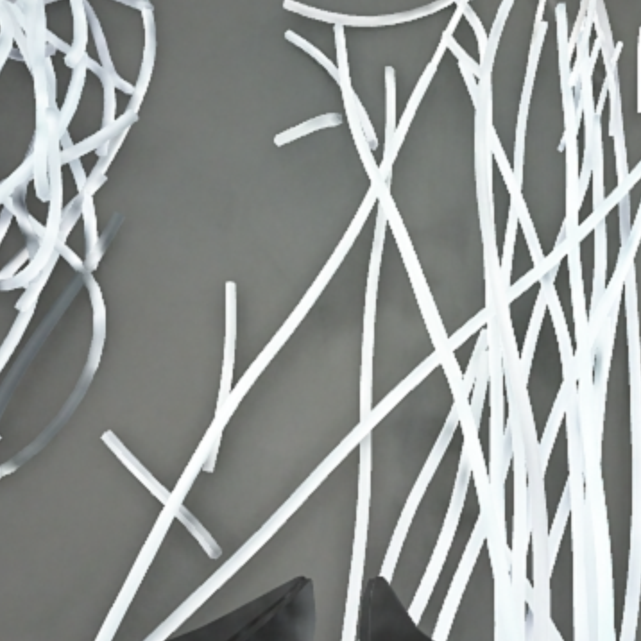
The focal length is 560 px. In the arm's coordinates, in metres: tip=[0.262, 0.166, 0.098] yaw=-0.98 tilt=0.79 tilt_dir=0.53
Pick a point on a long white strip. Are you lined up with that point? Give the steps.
Long white strip: pixel (487, 230)
Where the gripper would land if lowered vertically: (351, 560)
Offset right in the picture ≈ 0.042 m
Offset up in the picture ≈ 0.103 m
Picture right, in the arm's axes = (cos(yaw), sin(yaw)) = (cos(-0.98), sin(-0.98)) = (0.557, -0.830)
Picture up, in the arm's axes = (-sin(yaw), cos(yaw)) = (0.830, 0.557)
Move = offset right × picture right + offset up × picture up = 0.042 × (0.557, -0.830) + 0.103 × (0.830, 0.557) = (0.109, 0.023) m
New position = tip + move = (0.262, 0.166) + (0.109, 0.023) = (0.371, 0.189) m
Length of the move = √(0.109² + 0.023²) = 0.111 m
Lined up (within 0.02 m)? 0.111 ≥ 0.02, so no
